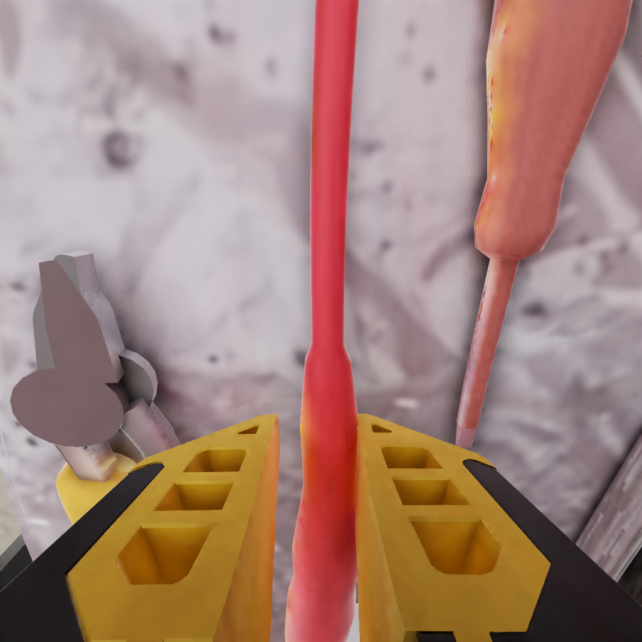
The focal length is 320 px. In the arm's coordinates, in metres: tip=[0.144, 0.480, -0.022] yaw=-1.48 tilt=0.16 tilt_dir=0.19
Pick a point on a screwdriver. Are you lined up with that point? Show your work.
Screwdriver: at (527, 71)
Spot straight below the gripper: (317, 388)
Gap right in the image ≈ 0.045 m
Gap up in the image ≈ 0.088 m
Image right, in the arm's axes = (cos(yaw), sin(yaw)) = (cos(-1.48), sin(-1.48)) = (0.091, -0.996)
Image up, in the arm's axes = (-sin(yaw), cos(yaw)) = (0.996, 0.091)
Move = gap right × image right + gap up × image up = 0.045 × (0.091, -0.996) + 0.088 × (0.996, 0.091) = (0.092, -0.037) m
New position = tip + move = (0.144, 0.480) + (0.092, -0.037) = (0.236, 0.443) m
Distance to move = √(0.092² + (-0.037)²) = 0.099 m
Lined up (within 0.02 m)? 0.099 ≥ 0.02, so no
